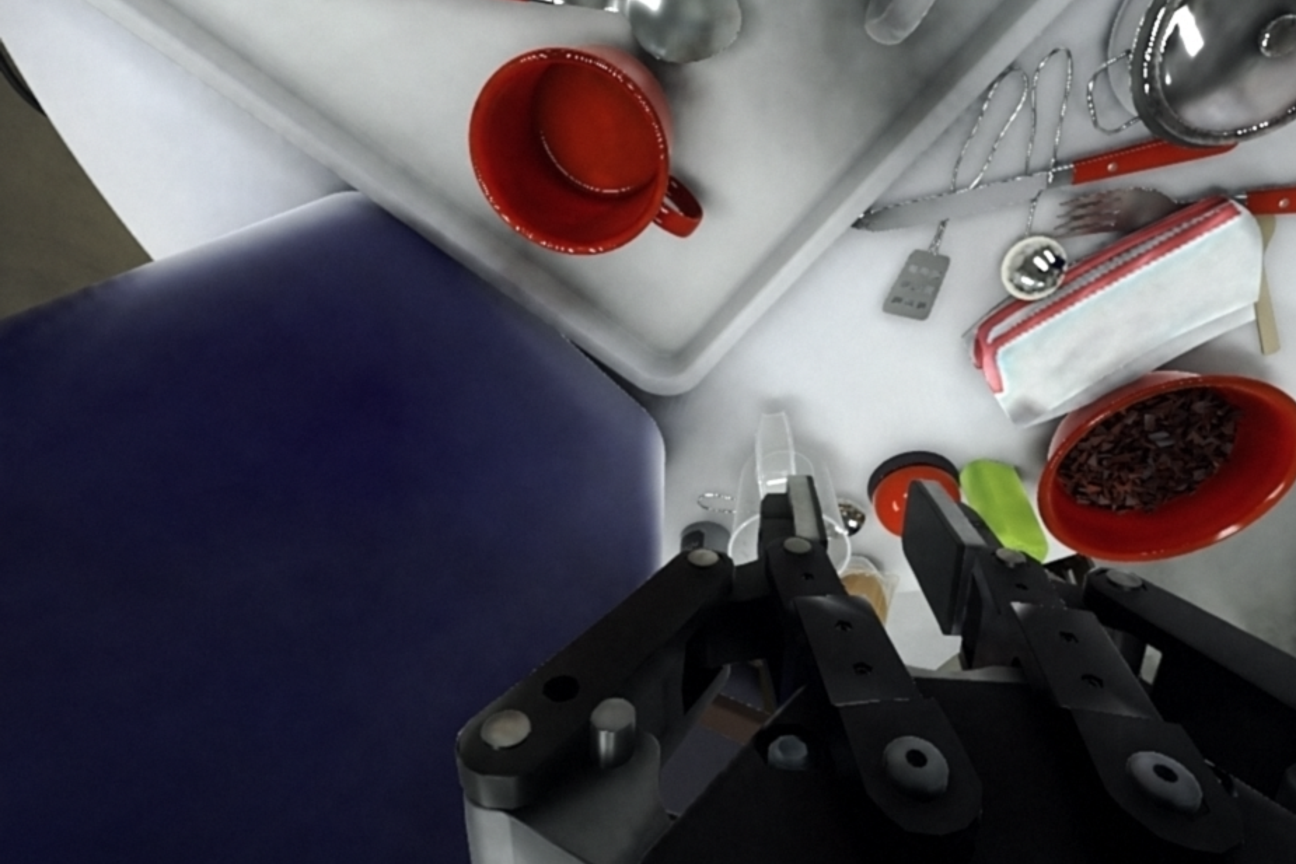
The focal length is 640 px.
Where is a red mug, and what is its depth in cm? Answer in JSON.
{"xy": [601, 143], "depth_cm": 36.0}
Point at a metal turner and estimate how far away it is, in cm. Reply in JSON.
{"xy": [915, 256], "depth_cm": 39.5}
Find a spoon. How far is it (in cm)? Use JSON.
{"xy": [688, 0], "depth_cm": 31.3}
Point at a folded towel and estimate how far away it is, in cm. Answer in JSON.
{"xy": [1037, 375], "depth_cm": 40.7}
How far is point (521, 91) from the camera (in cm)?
31.8
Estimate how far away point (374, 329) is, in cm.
29.8
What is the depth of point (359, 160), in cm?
35.7
